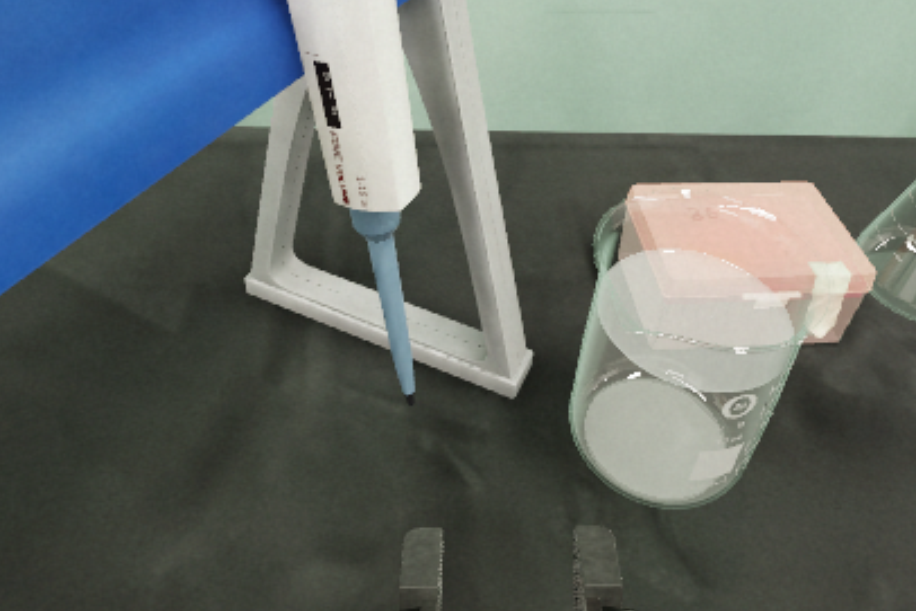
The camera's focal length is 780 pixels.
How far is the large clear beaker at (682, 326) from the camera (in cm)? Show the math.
Real span ≈ 13.8 cm
Endpoints: (598, 477), (751, 203)
Span in pixels = √((751 − 598)² + (477 − 203)²) = 314 px
Distance from the camera = focal length × real span ÷ span in pixels = 780 × 13.8 ÷ 314 = 34.3 cm
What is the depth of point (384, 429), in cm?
37.1
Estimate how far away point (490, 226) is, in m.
0.341
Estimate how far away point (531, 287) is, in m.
0.454
